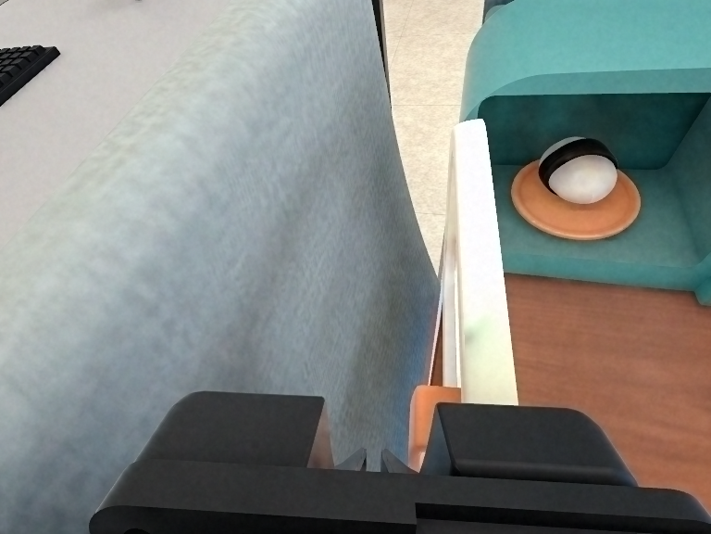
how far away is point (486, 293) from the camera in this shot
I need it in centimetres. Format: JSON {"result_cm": 10.6}
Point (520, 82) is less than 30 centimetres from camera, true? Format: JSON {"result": true}
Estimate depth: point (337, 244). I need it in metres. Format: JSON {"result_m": 0.204}
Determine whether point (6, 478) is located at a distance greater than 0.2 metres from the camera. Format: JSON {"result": false}
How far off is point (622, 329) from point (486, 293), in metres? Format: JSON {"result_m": 0.196}
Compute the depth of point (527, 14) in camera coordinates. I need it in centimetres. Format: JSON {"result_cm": 19.7}
